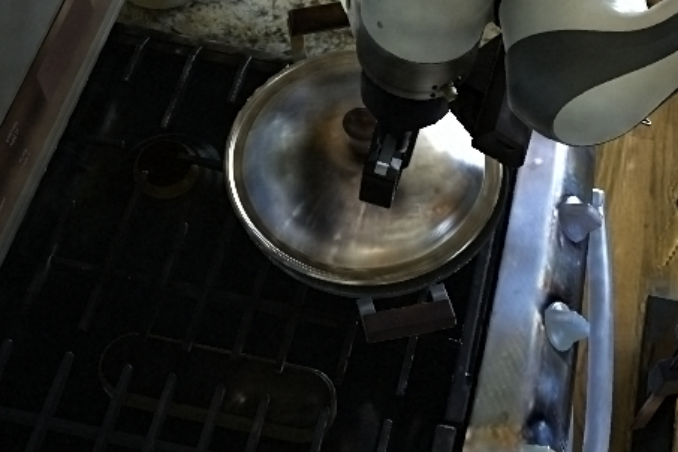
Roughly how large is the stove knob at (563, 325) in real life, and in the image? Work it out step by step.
True span ≈ 3.8 cm
Endpoints: (549, 340), (576, 312)
Span in pixels = √((576 - 549)² + (340 - 312)²) = 39 px
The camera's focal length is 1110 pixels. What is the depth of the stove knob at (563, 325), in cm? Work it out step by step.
Distance from the camera = focal length · true span / span in pixels = 1110 · 3.8 / 39 = 108.2 cm
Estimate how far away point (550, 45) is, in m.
0.667
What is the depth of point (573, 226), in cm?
116.4
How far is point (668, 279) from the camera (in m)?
2.181
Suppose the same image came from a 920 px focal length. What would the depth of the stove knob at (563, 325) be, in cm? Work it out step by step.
Distance from the camera = focal length · true span / span in pixels = 920 · 3.8 / 39 = 89.6 cm
